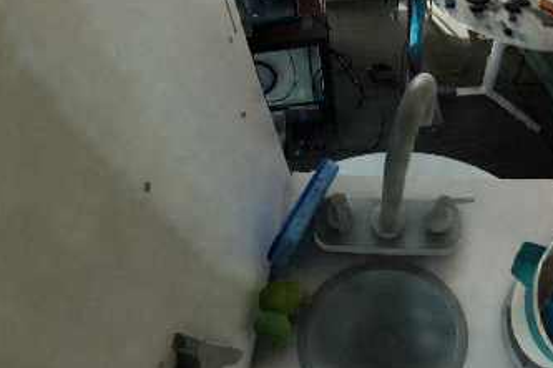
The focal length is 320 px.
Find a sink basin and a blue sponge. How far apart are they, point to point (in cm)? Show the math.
Sink basin: pixel (396, 312), depth ≈ 32.2 cm
Blue sponge: pixel (311, 201), depth ≈ 29.7 cm
Difference across the image ≈ 16.5 cm
Depth difference = 32.2 − 29.7 = 2.5 cm
Distance = √(difference across the image² + depth difference²) = √(16.5² + 2.5²) = 16.7 cm
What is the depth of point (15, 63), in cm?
6.4
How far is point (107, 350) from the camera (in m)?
0.097
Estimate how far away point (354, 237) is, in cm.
31.5
